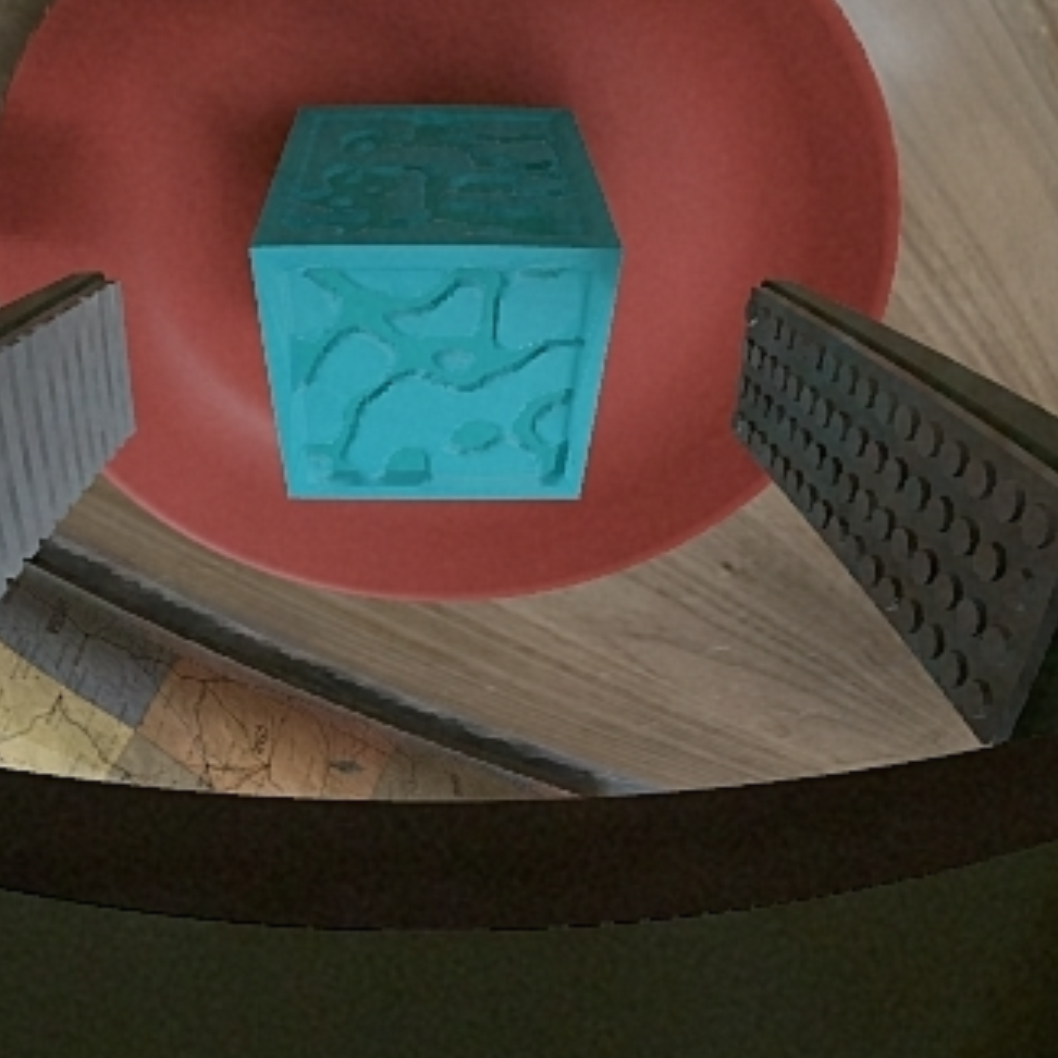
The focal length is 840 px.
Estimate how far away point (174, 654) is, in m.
0.24
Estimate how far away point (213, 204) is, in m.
0.16
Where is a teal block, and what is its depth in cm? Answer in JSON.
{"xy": [452, 223], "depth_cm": 11.5}
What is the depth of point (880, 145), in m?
0.12
